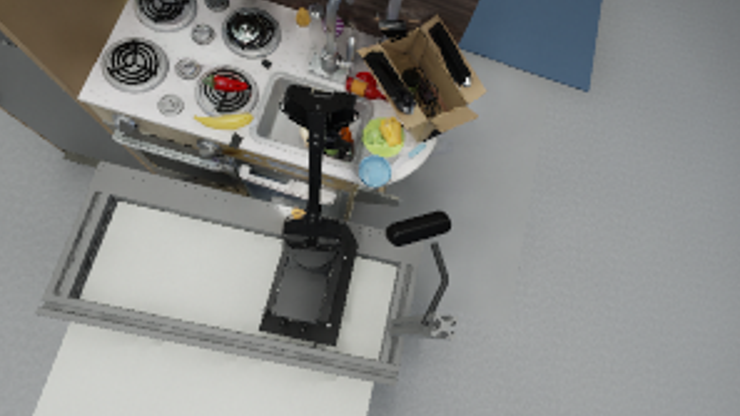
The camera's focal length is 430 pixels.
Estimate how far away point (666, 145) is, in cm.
186.5
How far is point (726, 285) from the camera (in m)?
1.752
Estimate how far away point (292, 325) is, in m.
0.865
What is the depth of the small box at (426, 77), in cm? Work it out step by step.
Actual size: about 24.9 cm
Edges: (390, 19), (447, 111)
Size in pixels = sqrt((447 - 390)^2 + (111 - 19)^2) = 108 px
Depth = focal length * actual size / size in pixels = 430 * 24.9 / 108 = 99.1 cm
